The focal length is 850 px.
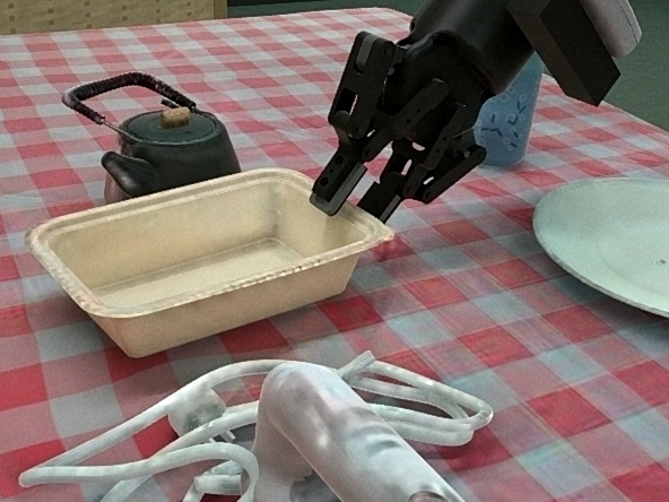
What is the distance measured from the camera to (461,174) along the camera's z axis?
1.854 ft

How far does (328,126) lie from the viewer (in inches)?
30.75

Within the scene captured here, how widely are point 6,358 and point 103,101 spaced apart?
0.406 meters

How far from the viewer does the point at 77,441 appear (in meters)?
0.404

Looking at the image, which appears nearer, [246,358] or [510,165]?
[246,358]

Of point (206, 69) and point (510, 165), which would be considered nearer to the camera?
point (510, 165)

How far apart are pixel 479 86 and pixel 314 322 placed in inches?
7.24

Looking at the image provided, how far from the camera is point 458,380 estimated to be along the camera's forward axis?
46.0 centimetres

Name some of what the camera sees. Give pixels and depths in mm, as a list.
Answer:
- beige rectangular food box (199, 267): 542 mm
- white round plate (620, 235): 604 mm
- dark grey teapot (124, 180): 550 mm
- white handheld appliance (361, 475): 270 mm

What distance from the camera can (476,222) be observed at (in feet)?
2.054

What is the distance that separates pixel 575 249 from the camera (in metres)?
0.570

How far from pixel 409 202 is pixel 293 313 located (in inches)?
7.06

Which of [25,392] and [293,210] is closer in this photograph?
[25,392]

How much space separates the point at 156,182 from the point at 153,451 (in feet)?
0.712

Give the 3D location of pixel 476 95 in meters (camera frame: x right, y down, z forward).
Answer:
(0.091, -0.100, 0.542)

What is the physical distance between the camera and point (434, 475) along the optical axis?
26.7 centimetres

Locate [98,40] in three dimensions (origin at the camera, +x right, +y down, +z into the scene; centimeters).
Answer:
(-27.3, -24.4, 98.2)

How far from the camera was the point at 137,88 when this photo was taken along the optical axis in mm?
842
